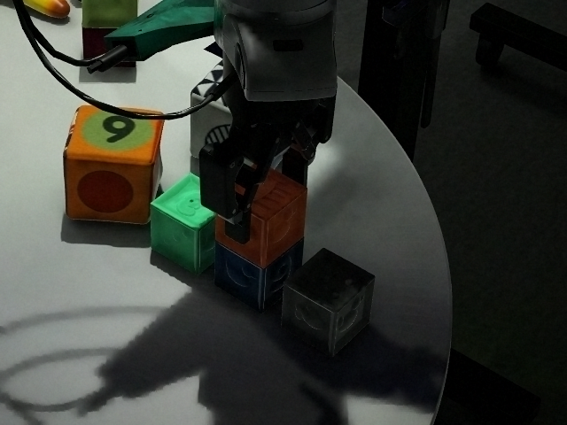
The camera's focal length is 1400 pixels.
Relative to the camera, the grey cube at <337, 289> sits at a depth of 3.7 feet.
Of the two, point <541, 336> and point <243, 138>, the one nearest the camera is point <243, 138>.
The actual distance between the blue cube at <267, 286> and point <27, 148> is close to 1.0 feet.
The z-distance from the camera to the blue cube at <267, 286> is 3.9 feet.
